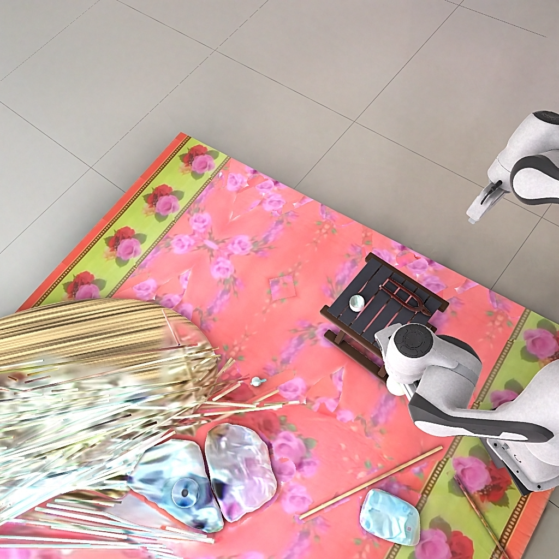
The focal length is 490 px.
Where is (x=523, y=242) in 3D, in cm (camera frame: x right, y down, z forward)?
(82.9, -12.7, 165.5)

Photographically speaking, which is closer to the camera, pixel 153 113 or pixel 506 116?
pixel 506 116

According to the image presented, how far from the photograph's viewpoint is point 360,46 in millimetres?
2148

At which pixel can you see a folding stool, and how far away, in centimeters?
[370,272], 142.0 centimeters

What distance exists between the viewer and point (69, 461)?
1506mm

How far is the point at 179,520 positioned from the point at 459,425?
3.103ft

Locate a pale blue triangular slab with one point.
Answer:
(171, 464)

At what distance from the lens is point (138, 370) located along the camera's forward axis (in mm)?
1585

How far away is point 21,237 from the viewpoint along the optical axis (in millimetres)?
1954

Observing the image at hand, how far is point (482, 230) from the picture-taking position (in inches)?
66.67

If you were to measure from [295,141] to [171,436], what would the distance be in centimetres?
121.1

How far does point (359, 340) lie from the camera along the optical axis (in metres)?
1.342

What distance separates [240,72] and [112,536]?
1.866 metres

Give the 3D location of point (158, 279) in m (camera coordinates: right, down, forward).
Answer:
(-0.444, -0.001, 1.786)

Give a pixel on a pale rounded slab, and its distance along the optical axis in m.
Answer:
[230, 455], 1.450 m

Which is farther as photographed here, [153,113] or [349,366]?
[153,113]

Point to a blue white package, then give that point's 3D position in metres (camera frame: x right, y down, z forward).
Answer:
[381, 514], at (0.278, 0.642, 1.330)

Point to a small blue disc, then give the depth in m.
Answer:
(188, 487), 1.424 m

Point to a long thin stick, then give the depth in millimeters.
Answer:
(331, 501), 1390 millimeters

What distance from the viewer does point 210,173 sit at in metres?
1.961

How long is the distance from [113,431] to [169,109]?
54.19 inches

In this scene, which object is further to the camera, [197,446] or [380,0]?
[380,0]

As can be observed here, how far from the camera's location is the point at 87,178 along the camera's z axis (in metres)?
2.039
